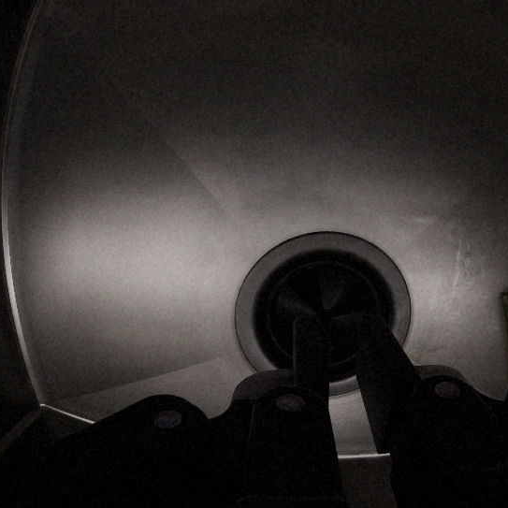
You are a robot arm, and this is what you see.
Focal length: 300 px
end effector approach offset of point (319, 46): 0.088 m
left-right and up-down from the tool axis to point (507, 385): 0.167 m to the right, then 0.096 m down
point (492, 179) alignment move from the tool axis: 0.120 m to the right, then 0.065 m up
